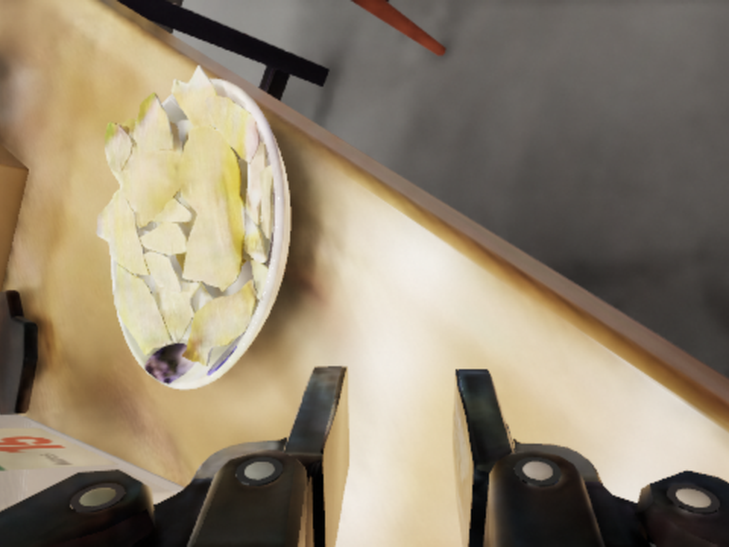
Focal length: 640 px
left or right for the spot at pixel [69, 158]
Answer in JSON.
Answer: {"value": "left"}
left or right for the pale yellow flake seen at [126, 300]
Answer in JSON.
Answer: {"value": "left"}
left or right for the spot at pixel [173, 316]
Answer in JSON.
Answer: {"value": "left"}
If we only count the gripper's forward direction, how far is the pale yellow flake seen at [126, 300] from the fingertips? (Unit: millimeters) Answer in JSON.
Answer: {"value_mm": 179}
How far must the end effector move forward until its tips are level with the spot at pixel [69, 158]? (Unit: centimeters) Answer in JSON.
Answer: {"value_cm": 32.9}
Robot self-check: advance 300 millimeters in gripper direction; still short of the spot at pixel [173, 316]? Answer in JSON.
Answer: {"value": false}
